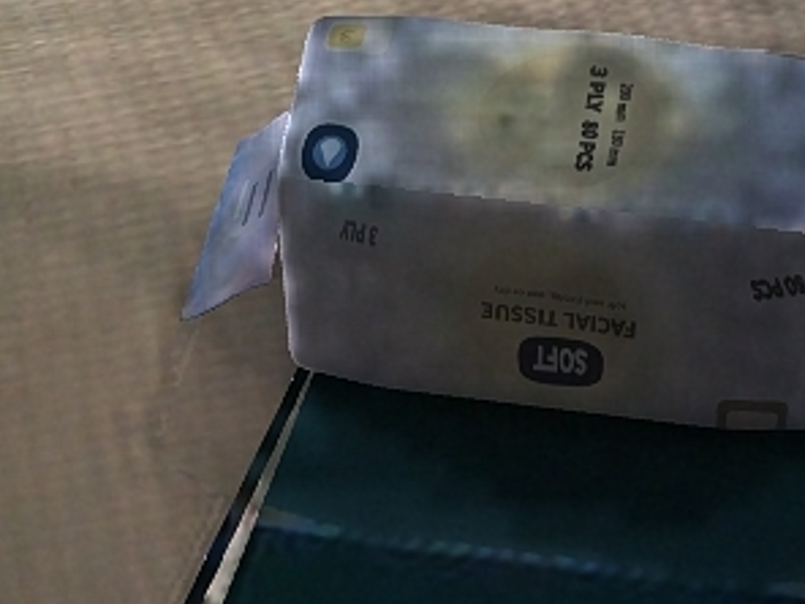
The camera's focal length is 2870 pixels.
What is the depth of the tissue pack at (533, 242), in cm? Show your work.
True size ≈ 13.7 cm
Endpoints: (514, 402), (560, 30)
Size in pixels = sqrt((560 - 514)^2 + (402 - 30)^2) = 375 px
Depth = focal length * true size / size in pixels = 2870 * 13.7 / 375 = 104.9 cm
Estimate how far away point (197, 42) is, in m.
1.245
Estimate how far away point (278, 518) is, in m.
1.039
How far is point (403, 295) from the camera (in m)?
1.029
